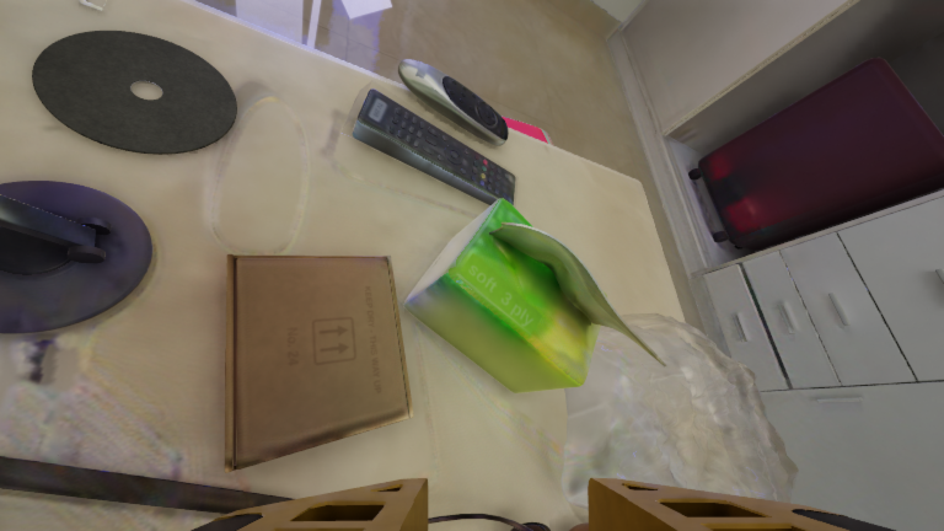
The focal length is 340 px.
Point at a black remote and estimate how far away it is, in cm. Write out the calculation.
Location: (407, 134)
Edge pixels: (353, 105), (517, 185)
Apparent span = sqrt((517 - 353)**2 + (185 - 105)**2) = 182 px
Actual span ~ 17.6 cm
Depth = focal length * actual span / apparent span = 340 * 17.6 / 182 = 32.9 cm
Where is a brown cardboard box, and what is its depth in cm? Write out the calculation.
Location: (299, 353)
Edge pixels: (318, 445), (320, 255)
Apparent span = sqrt((320 - 318)**2 + (445 - 255)**2) = 190 px
Actual span ~ 10.7 cm
Depth = focal length * actual span / apparent span = 340 * 10.7 / 190 = 19.1 cm
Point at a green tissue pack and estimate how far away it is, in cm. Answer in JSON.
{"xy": [525, 289], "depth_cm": 22.5}
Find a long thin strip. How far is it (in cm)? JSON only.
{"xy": [221, 500], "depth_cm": 17.5}
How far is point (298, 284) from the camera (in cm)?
20.0
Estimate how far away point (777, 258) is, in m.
1.183
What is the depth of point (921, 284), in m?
0.913
